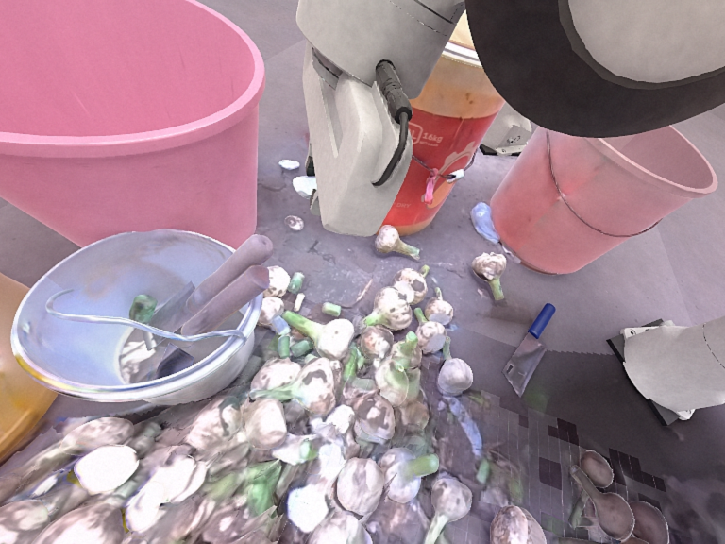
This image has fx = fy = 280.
The nearer to the camera, of point (711, 358) and point (618, 81), is point (618, 81).
Between point (618, 81) and the cleaver @ (527, 349), the distance is 51.8 cm.
Between the pink pail @ (567, 203) and point (355, 110), the distance is 45.7 cm.
The image puts the pink pail @ (567, 203) at a depth of 43.1 cm.
Of point (127, 215) and the cleaver @ (527, 349), the camera is closer to point (127, 215).
From where the picture was taken, point (355, 110) is about 15.4 cm away.
